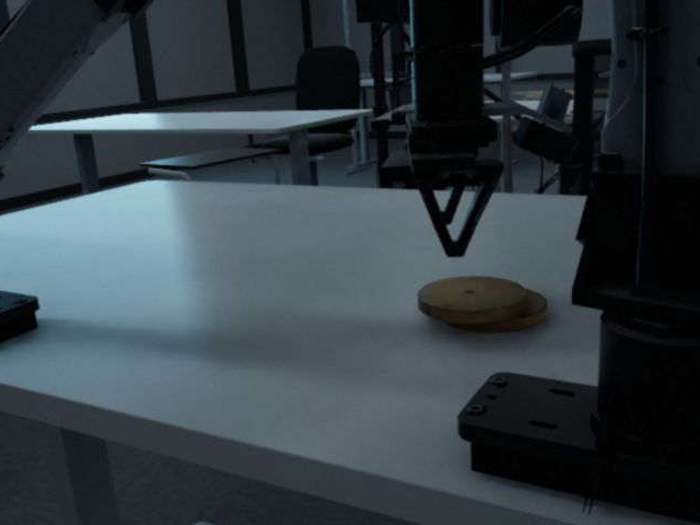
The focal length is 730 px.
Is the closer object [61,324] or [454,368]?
[454,368]

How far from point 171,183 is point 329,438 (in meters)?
1.081

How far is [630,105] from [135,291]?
0.565 m

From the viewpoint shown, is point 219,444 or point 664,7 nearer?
point 664,7

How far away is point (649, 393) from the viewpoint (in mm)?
333

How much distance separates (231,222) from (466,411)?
705 millimetres

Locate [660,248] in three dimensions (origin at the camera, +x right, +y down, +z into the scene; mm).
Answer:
(144, -6, 334)

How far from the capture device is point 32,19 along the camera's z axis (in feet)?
1.884

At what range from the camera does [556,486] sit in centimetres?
37.0

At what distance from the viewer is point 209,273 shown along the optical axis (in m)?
0.798

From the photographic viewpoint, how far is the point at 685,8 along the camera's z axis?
11.24 inches

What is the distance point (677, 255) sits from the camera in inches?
12.97

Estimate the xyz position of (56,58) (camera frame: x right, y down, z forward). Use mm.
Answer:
(-232, -161, 582)

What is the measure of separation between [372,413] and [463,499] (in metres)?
0.104

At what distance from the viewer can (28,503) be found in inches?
66.22

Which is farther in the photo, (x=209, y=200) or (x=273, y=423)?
(x=209, y=200)

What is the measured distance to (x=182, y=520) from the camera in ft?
5.177
